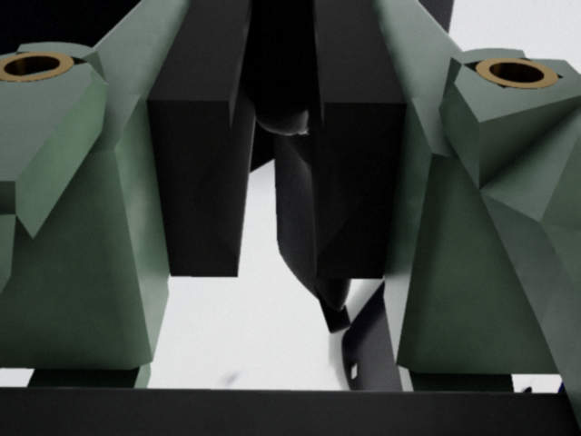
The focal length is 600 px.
The distance between the lens and the spot at (331, 256) is 6.5 centimetres.
The camera depth at the spot at (418, 153) is 4.9 centimetres.
Looking through the camera, the spot at (255, 14) is about 8.6 centimetres away.
The spot at (354, 382) and the spot at (133, 382) differ in depth, and the closer of them is the spot at (133, 382).
The distance between the camera and the spot at (394, 75) comes out to 6.0 centimetres.
Looking through the camera, the spot at (320, 64) is about 6.2 centimetres away.
Measured point to point, the spot at (255, 14) and the spot at (418, 153) are 4.6 centimetres apart.
